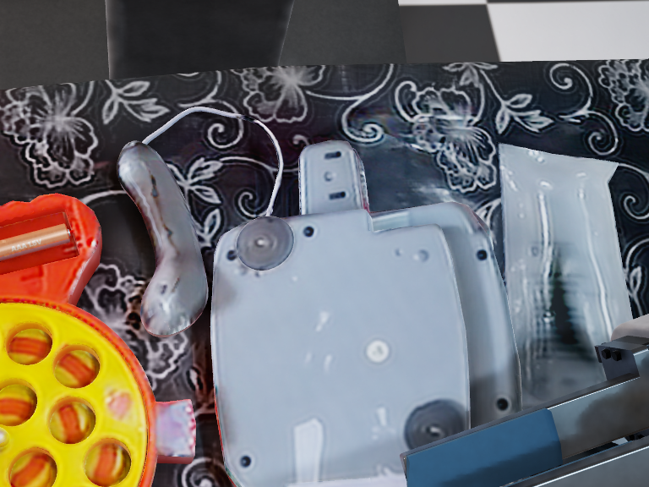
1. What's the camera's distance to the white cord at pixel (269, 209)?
50 centimetres
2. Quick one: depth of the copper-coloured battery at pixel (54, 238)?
48 centimetres
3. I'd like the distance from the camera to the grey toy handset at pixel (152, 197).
49 centimetres
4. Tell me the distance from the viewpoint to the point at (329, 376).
45 centimetres
